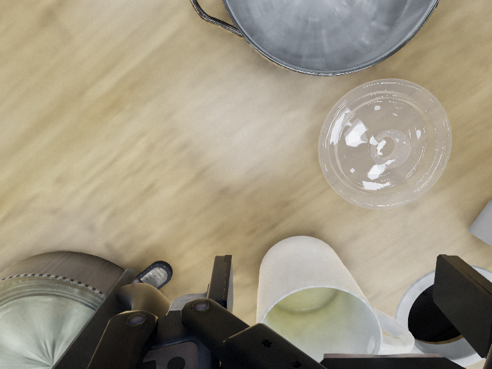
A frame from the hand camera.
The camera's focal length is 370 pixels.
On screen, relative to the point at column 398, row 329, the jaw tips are higher.
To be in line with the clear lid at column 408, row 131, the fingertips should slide 73mm to the right.
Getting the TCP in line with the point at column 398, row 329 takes 60mm to the right and 72mm down.
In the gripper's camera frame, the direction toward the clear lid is up.
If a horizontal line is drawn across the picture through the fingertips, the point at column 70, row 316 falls below it.
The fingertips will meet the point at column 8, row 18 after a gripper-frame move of 199mm to the left, 125mm up and 107mm forward.
